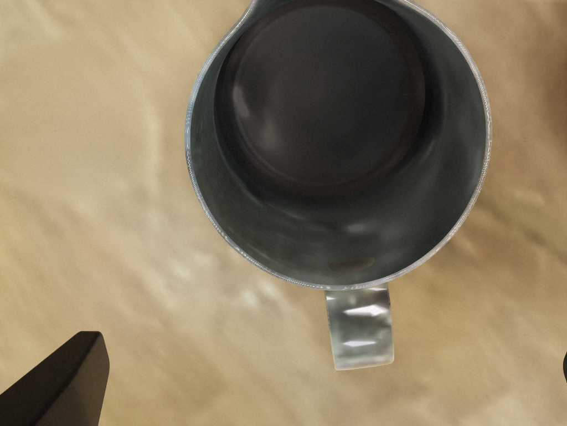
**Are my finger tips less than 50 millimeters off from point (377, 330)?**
yes

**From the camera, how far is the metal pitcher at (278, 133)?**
approx. 219 millimeters

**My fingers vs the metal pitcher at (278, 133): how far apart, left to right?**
12 millimeters to the left

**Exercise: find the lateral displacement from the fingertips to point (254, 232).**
18 millimeters to the left

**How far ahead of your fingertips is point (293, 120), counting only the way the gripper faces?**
approx. 118 millimeters

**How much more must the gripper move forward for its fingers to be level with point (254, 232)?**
approx. 49 millimeters

